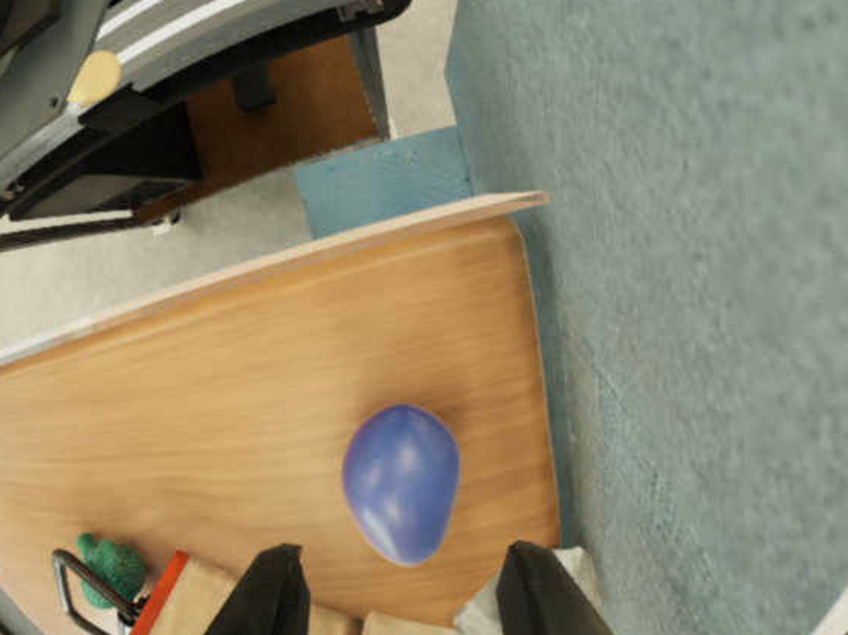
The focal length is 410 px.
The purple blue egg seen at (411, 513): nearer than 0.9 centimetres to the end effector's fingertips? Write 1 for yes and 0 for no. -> 0
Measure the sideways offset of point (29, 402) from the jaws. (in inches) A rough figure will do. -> left by 8 inches
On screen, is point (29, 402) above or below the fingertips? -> above
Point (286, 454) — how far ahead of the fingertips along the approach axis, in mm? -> ~63 millimetres
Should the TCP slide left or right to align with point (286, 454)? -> left
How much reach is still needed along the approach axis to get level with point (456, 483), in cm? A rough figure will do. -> ~3 centimetres
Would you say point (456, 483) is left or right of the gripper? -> right
